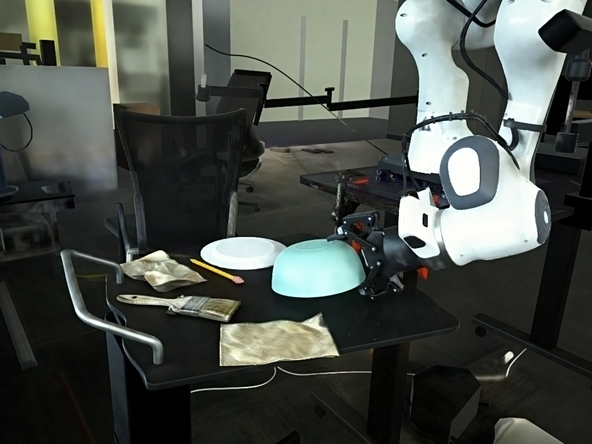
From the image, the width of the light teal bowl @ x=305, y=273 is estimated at 15.9 cm.
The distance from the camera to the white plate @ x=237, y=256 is 101.3 cm.
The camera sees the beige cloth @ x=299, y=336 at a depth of 73.6 cm.
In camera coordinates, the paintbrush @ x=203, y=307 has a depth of 79.5 cm.
